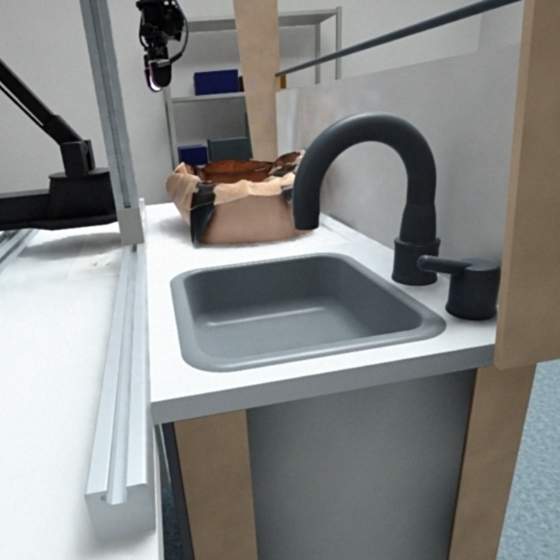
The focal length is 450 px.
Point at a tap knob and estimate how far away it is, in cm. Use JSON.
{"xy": [473, 286], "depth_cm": 34.8}
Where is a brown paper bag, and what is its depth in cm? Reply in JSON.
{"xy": [236, 221], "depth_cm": 60.8}
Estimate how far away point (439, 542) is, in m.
0.400
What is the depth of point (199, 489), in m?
0.324
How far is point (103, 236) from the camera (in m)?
0.789
